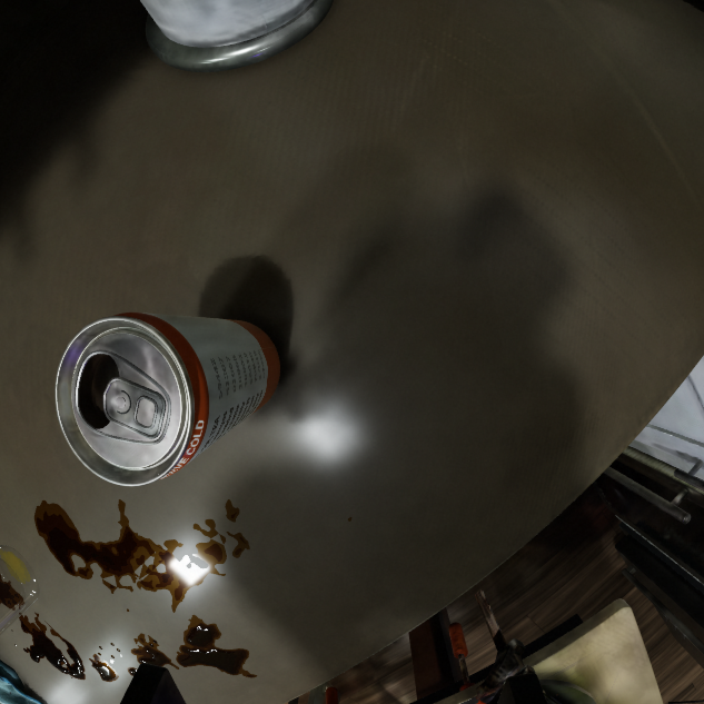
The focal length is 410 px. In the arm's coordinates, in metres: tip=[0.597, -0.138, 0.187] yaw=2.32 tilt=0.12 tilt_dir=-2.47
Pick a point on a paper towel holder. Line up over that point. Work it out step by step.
Paper towel holder: pixel (274, 38)
Where the gripper would land: (351, 472)
Error right in the picture ≈ -0.051 m
Error up in the picture ≈ 0.290 m
Picture right, in the arm's axes = (cos(yaw), sin(yaw)) = (cos(2.32), sin(2.32)) = (-0.681, 0.732)
Picture up, in the arm's axes = (-sin(yaw), cos(yaw)) = (-0.732, -0.681)
Move = error right · picture right + error up · picture up = -0.051 · (-0.681, 0.732) + 0.290 · (-0.732, -0.681) = (-0.178, -0.235) m
Goal = tip + move = (0.597, -0.138) + (-0.178, -0.235) = (0.419, -0.373) m
Distance to move = √((-0.178)² + (-0.235)²) = 0.295 m
Lined up already (within 0.02 m)? 0.295 ≥ 0.02, so no
